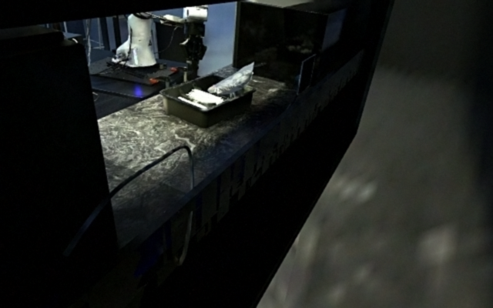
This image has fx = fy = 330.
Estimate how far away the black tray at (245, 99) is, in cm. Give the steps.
Physical size ≈ 34.8 cm
Edge pixels: (169, 113), (252, 87)
Size in the image = √((252 − 169)² + (113 − 87)²) = 87 px
Distance from the camera = focal length × physical size ÷ size in the image = 330 × 34.8 ÷ 87 = 132.0 cm
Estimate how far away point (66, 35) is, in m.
2.00
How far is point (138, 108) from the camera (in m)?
1.25
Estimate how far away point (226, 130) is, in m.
1.16
